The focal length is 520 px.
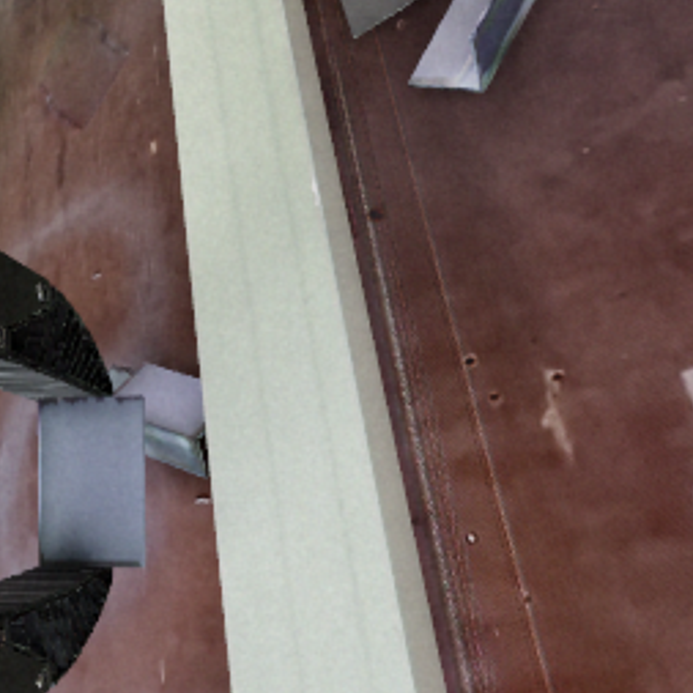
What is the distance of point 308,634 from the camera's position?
0.148m

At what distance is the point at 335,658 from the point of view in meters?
0.142

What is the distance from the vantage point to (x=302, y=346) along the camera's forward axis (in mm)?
195

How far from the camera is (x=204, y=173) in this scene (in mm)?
254

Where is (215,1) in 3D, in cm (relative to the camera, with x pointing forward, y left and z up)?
(29.8, 7.0, 15.8)

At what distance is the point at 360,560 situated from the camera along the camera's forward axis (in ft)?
0.502

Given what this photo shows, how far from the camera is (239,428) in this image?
191 mm

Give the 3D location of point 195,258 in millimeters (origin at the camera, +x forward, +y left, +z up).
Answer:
(235, 69, 33)

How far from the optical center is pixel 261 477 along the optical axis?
0.178m

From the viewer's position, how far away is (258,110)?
25.4cm

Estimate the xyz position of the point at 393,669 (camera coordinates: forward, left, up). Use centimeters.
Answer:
(13.6, -1.3, -9.6)

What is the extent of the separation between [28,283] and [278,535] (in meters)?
0.106

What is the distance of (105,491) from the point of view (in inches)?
6.19
